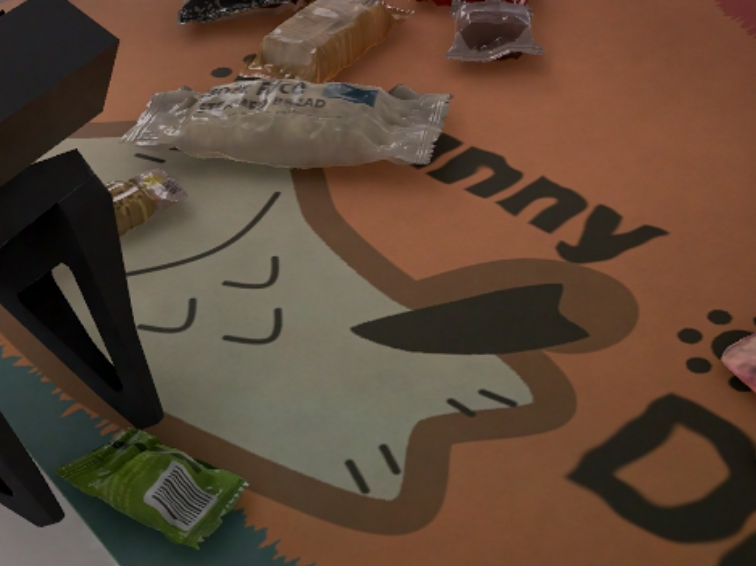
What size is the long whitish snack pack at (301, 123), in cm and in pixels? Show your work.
Real span ≈ 13.5 cm
Edge pixels: (140, 116), (441, 130)
Span in pixels = sqrt((441 - 140)^2 + (130 - 116)^2) = 301 px
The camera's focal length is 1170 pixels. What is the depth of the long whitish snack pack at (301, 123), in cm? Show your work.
Depth = focal length * real span / span in pixels = 1170 * 13.5 / 301 = 52.5 cm
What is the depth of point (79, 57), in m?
0.270
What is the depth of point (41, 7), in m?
0.275
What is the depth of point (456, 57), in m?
0.551
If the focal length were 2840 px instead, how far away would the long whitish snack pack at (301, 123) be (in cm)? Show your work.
Depth = focal length * real span / span in pixels = 2840 * 13.5 / 301 = 127.4 cm
